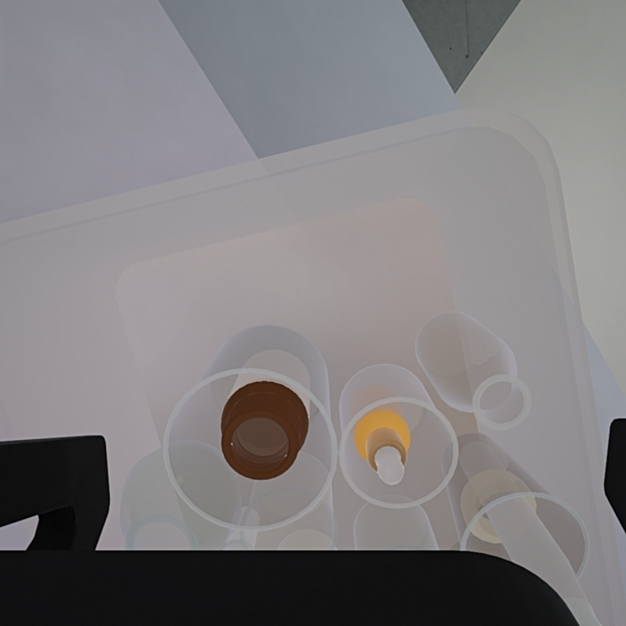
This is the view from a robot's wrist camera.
Operator: Between the small clear bottle seen at (494, 397) and the spot at pixel (105, 621), what's the distance? I need it in meters.
Robot: 0.282 meters
Operator: Of the two, the spot at pixel (172, 384) and the small clear bottle seen at (494, 397), which one is farther back?
Robot: the spot at pixel (172, 384)
Operator: Depth reading at the spot at pixel (395, 248)? I need it in meters.
Robot: 0.317 meters
Operator: Can you tell if the spot at pixel (105, 621) is closer to the camera than the spot at pixel (93, 469)? Answer yes or no.
Robot: yes
Operator: Looking at this photo, what's the depth of the spot at pixel (335, 324)? I need it in meters.
Robot: 0.326 meters
